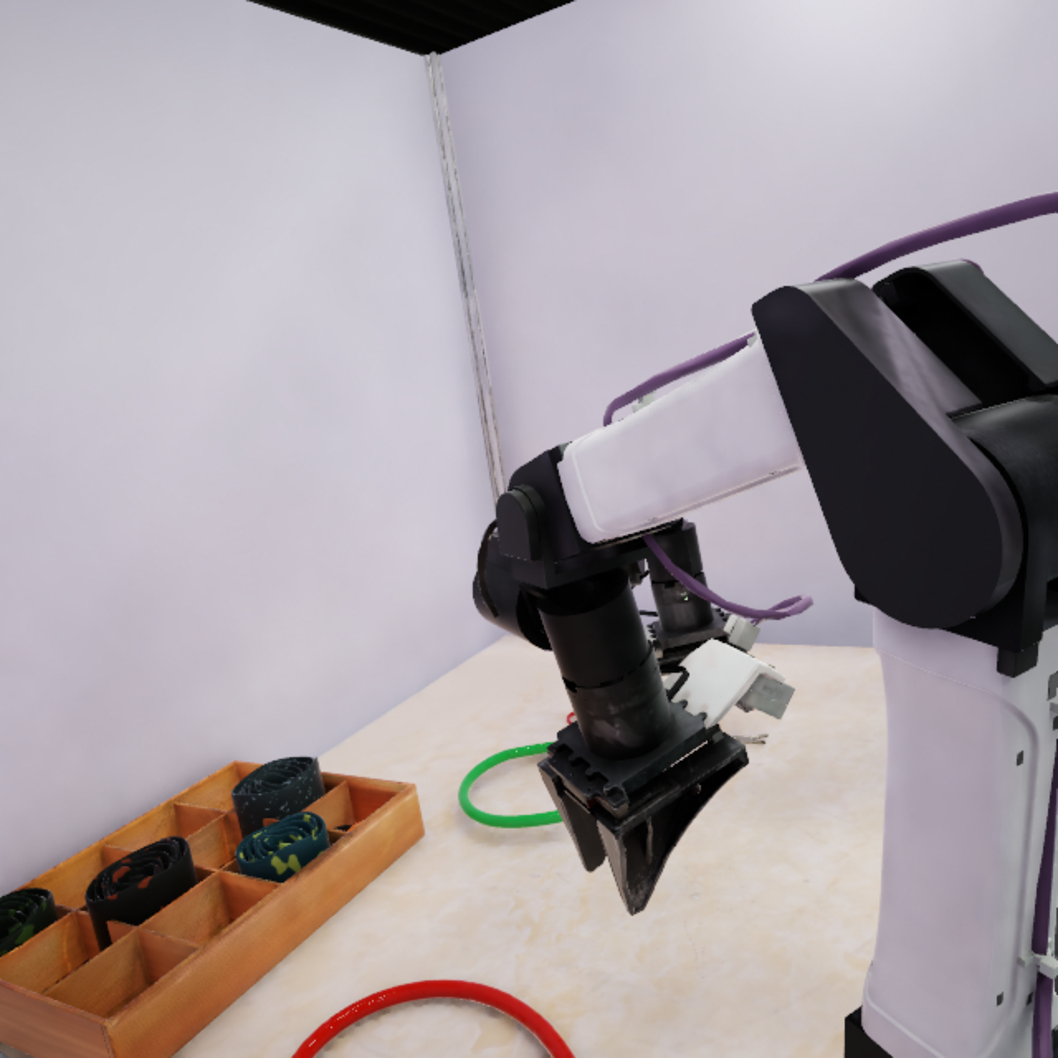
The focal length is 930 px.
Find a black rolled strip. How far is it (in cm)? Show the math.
Location: (260, 797)
Opposite edges: (235, 810), (320, 770)
Apparent size = sqrt((320 - 235)^2 + (810 - 770)^2) = 94 px
True size: about 8.9 cm
Distance from the camera = focal length * true size / apparent size = 930 * 8.9 / 94 = 88.1 cm
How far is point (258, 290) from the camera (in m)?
1.126
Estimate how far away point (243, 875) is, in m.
0.798
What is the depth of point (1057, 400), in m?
0.314
